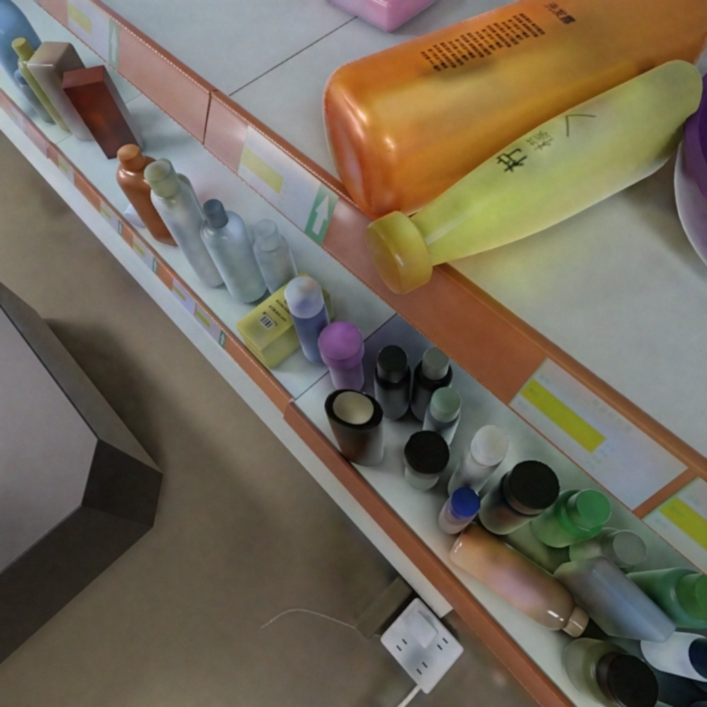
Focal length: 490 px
Q1. What distance separates point (122, 259) from the camera (meters)?
A1. 1.09 m

Q2. Between the yellow bottle at (573, 160) and the purple bottle at (349, 346), which is at greater depth?
A2. the purple bottle

Q3. Pick the farther one: point (276, 230) or point (72, 117).
A3. point (72, 117)

Q4. Tell me if point (91, 68) is beyond 1.7 m from the camera.
A4. no

Q5. Verify: point (112, 225) has smaller depth from the camera than point (39, 28).
A5. yes

Q6. Could you work out the distance between the yellow bottle at (573, 160) and point (39, 28) (meters)?
A6. 1.73 m

Q7. At what distance from the camera does point (704, 677) appear (meters)?
A7. 0.52 m

